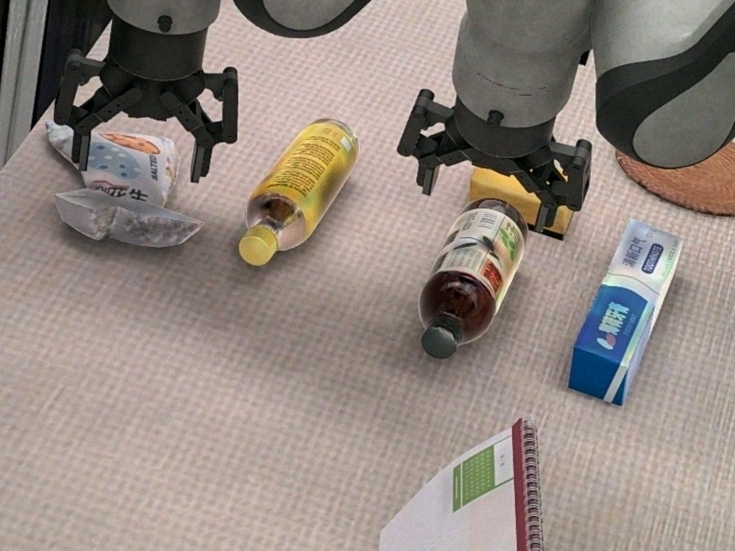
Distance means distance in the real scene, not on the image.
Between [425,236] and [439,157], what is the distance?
233 mm

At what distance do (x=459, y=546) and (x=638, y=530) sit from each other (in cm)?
27.5

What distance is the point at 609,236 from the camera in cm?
197.5

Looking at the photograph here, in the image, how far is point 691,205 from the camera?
204.0cm

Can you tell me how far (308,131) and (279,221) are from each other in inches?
5.43

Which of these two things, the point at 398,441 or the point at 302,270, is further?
the point at 302,270

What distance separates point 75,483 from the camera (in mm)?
1550

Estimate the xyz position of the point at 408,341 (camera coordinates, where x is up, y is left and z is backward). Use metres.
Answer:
(-0.053, -0.032, -1.776)

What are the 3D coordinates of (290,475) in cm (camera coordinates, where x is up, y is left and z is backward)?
(-14.5, 5.6, -160.6)

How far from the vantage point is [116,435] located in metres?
1.603

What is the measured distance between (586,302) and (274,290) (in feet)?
0.894

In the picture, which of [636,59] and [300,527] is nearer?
[636,59]

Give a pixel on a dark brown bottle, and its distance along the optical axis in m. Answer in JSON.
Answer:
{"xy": [477, 280], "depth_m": 1.758}

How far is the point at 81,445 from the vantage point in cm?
158.6

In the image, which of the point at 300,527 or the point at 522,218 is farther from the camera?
the point at 522,218

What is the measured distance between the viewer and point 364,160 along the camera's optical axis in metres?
1.996

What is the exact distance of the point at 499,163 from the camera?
1.677 meters

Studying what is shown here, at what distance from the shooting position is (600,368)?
175.2cm

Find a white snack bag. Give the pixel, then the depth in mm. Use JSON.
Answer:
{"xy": [120, 211], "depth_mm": 1784}
